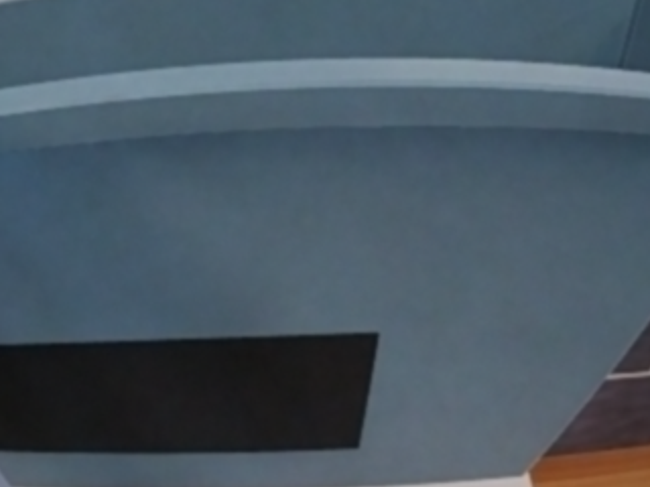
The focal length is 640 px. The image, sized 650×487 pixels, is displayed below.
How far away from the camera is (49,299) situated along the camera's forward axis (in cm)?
10.2

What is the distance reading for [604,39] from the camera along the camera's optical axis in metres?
0.124

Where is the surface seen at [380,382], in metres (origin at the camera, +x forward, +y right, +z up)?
(0.128, 0.012, -0.028)

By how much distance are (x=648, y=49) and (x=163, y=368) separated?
118 mm

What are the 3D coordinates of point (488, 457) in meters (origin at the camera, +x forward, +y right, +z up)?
(0.161, 0.045, -0.056)

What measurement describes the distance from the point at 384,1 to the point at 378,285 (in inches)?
2.17

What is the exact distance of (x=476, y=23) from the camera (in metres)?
0.122

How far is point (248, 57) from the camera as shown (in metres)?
0.123

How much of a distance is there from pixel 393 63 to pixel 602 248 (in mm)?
52

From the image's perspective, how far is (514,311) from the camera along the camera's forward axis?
11.3cm

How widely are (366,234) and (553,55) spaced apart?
65 millimetres

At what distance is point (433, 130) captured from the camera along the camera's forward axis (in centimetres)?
8.3

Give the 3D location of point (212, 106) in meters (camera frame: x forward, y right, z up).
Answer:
(0.072, -0.013, 0.016)

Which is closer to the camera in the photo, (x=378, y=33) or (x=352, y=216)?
(x=352, y=216)

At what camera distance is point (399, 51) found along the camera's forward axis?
0.125 m

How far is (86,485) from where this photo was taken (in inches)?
6.38

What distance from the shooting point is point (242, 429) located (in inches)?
5.47

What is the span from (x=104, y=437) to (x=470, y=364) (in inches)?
3.36

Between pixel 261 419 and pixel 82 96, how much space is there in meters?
0.088
